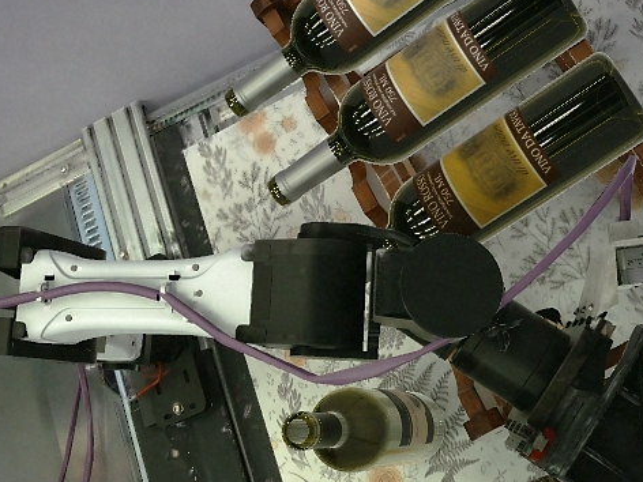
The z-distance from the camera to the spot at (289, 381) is 1045 mm.
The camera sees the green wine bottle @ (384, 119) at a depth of 727 mm.
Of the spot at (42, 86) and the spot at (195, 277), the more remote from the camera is the spot at (42, 86).
